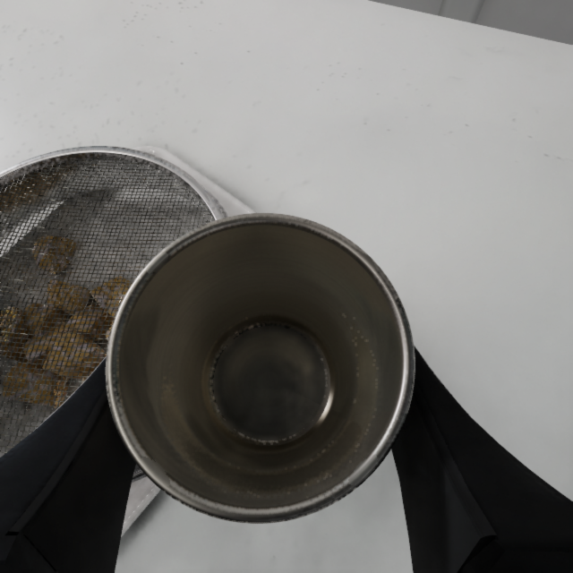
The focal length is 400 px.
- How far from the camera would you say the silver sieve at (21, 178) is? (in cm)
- 26.1 cm.
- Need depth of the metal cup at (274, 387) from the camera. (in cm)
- 15.1 cm.
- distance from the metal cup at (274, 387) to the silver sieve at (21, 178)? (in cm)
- 23.0 cm.
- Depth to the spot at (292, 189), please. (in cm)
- 30.3 cm.
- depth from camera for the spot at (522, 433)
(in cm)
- 23.2 cm.
